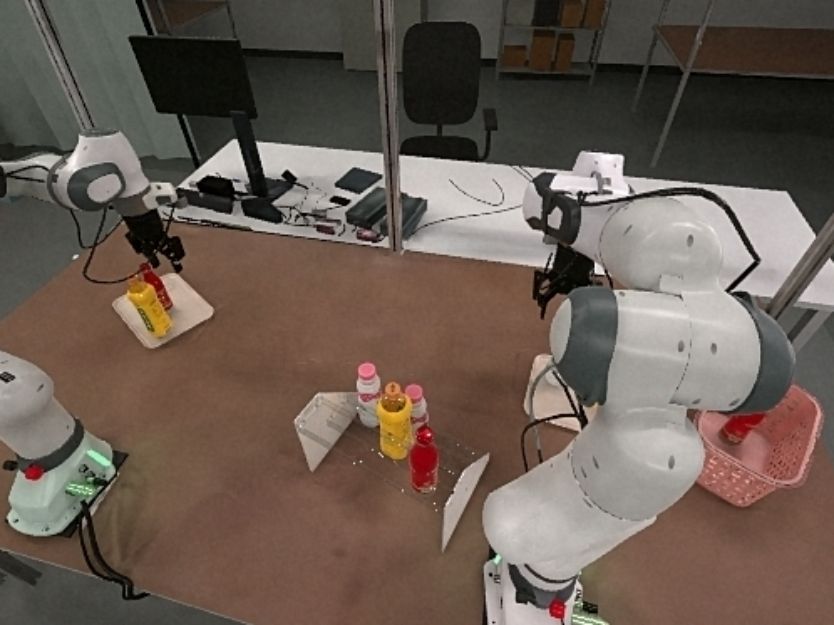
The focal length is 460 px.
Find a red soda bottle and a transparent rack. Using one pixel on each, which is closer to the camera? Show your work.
Red soda bottle: pixel (421, 454), depth ≈ 76.0 cm
Transparent rack: pixel (384, 453), depth ≈ 92.1 cm
Depths: 76.0 < 92.1
Answer: red soda bottle
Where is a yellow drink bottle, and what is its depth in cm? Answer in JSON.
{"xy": [391, 409], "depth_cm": 88.9}
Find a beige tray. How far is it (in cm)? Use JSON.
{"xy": [193, 315], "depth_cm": 147.4}
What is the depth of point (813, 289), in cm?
151.4
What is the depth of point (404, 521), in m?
1.001
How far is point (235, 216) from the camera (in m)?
1.899
